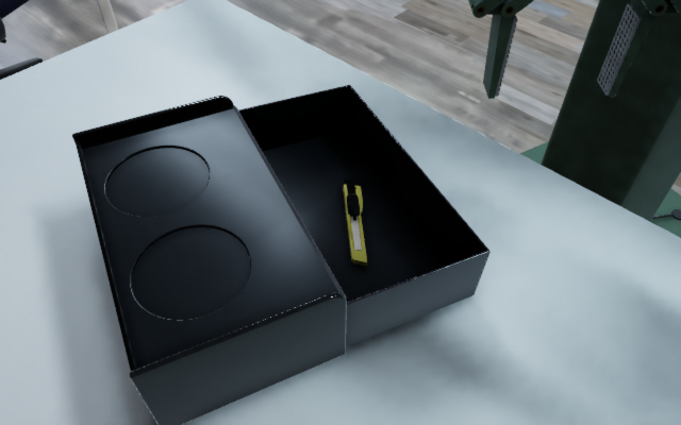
Please report the distance between the lens and the yellow utility knife seen at (354, 199).
A. 777 millimeters B. 346 millimeters C. 519 millimeters
C

Please report the distance between the lens and the black box seen at (193, 290).
A. 803 millimeters B. 385 millimeters
B

Please report the distance between the lens and point (451, 423).
A. 251 millimeters B. 392 millimeters C. 614 millimeters
B

Please report the distance between the lens and point (72, 411).
A. 216 millimeters B. 730 millimeters C. 397 millimeters
C

Please report the distance between the lens and point (648, 35).
A. 646 millimeters B. 1339 millimeters
A

